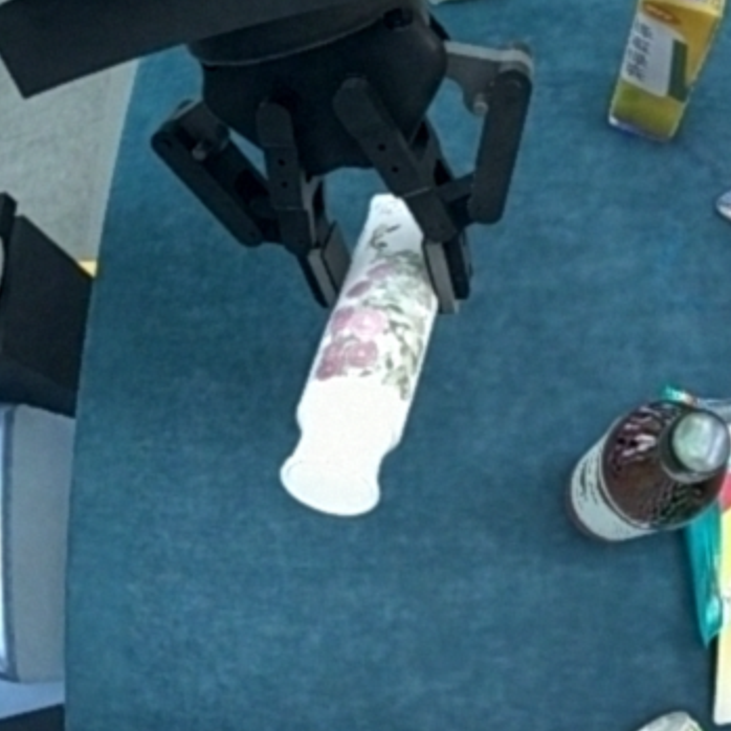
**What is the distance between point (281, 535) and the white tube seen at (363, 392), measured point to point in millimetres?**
approximately 283 millimeters

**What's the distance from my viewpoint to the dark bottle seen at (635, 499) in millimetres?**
approximately 301 millimeters

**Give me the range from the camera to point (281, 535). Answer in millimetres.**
approximately 470 millimeters

